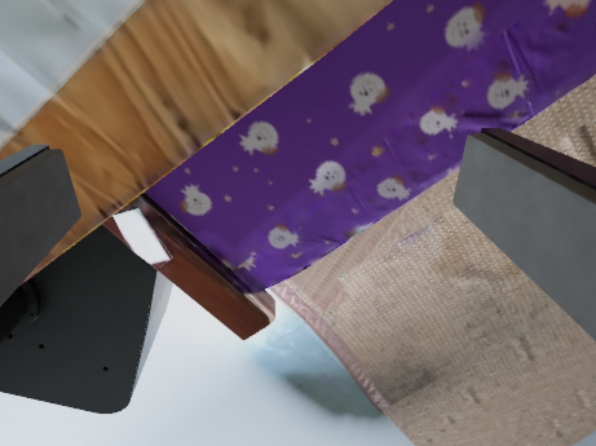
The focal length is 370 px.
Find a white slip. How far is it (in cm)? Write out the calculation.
Location: (146, 241)
Opposite edges: (123, 212), (160, 266)
Apparent span = sqrt((160 - 123)^2 + (266 - 212)^2) = 65 px
Real span ≈ 9.6 cm
Depth = focal length * real span / apparent span = 370 * 9.6 / 65 = 54.6 cm
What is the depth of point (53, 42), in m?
0.130
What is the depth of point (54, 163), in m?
0.078
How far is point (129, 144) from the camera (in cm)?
14.6
